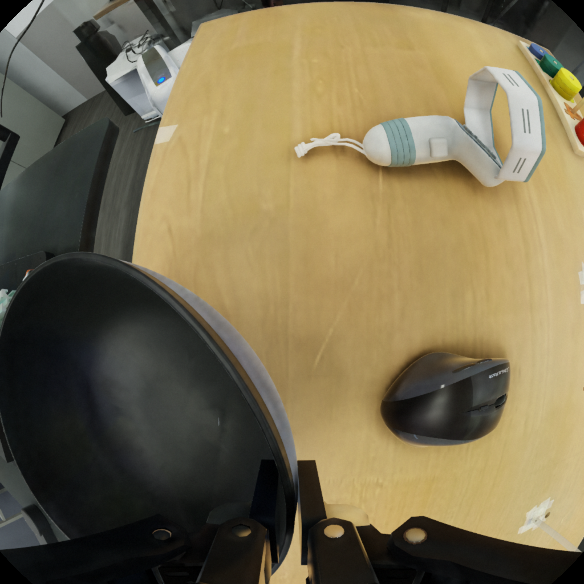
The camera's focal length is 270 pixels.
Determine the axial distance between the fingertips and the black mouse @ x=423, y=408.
54 millimetres
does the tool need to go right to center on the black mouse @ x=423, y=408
yep
